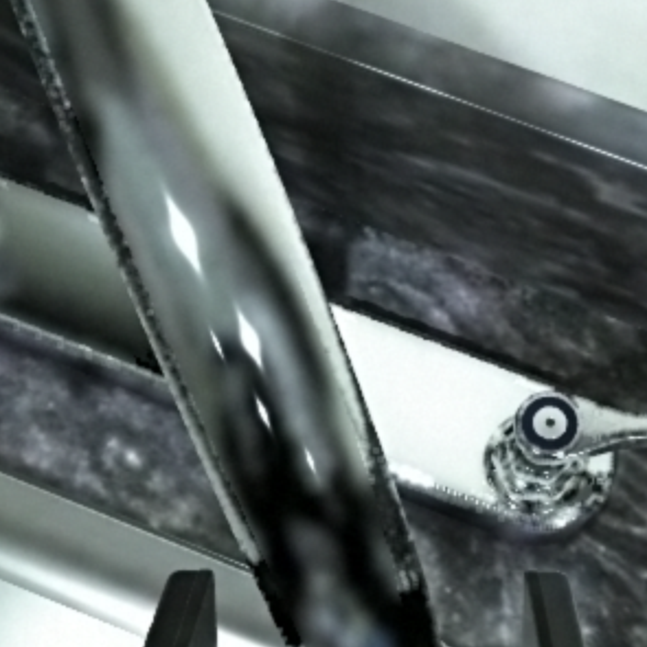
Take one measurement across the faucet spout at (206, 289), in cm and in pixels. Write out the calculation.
Real size ~ 1.8 cm
Endpoints: (140, 318), (306, 248)
Size in the image = sqrt((306 - 140)**2 + (318 - 248)**2) = 180 px
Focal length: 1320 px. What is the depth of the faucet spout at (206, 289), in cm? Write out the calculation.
Distance from the camera = focal length * real size / size in the image = 1320 * 1.8 / 180 = 13.2 cm
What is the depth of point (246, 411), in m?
0.13
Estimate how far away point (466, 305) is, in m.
0.44
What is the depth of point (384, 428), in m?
0.41
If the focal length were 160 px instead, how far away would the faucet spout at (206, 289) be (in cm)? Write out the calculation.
Distance from the camera = focal length * real size / size in the image = 160 * 1.8 / 180 = 1.6 cm
